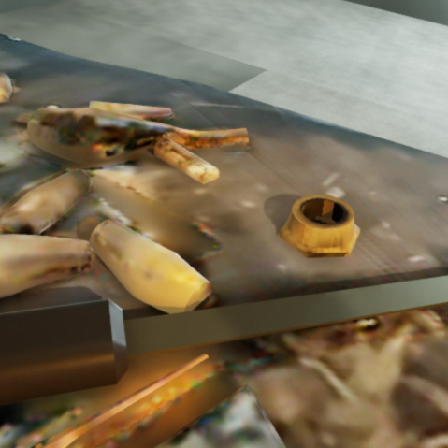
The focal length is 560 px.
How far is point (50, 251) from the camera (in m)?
0.166
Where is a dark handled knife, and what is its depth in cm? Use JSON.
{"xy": [82, 362], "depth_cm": 12.9}
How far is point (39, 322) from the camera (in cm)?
13.4
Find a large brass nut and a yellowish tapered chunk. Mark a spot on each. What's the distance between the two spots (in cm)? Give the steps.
Large brass nut: at (323, 206), depth ≈ 19.9 cm
Yellowish tapered chunk: at (158, 288), depth ≈ 15.8 cm
Difference across the image ≈ 5.6 cm
Depth difference = 19.9 - 15.8 = 4.1 cm
Total distance = √(difference across the image² + depth difference²) = √(5.6² + 4.1²) = 6.9 cm
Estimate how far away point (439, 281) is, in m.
0.169
